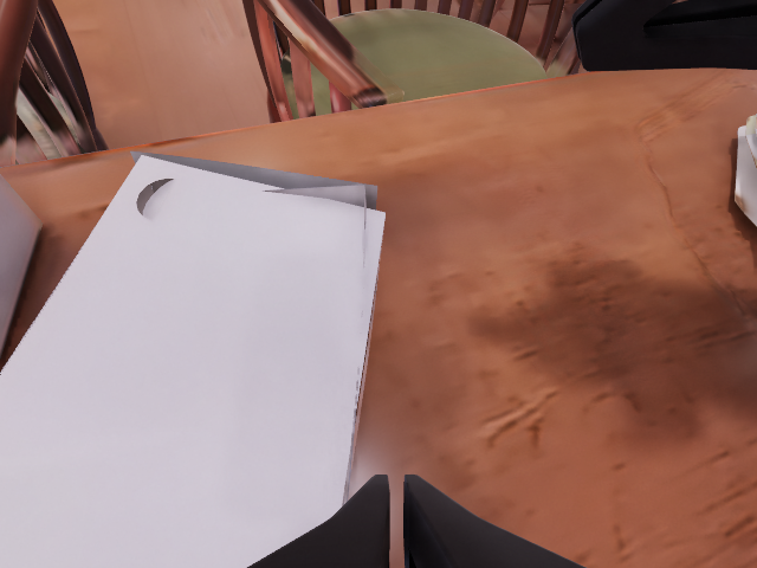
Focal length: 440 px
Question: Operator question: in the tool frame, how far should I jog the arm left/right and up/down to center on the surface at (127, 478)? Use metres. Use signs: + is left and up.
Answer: 0.08, -0.02

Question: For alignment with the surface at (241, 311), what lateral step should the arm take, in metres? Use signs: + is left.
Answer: 0.06

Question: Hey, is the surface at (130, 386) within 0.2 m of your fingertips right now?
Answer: Yep.

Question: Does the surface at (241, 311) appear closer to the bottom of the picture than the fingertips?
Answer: Nope.

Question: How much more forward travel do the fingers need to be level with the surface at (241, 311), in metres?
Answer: 0.08

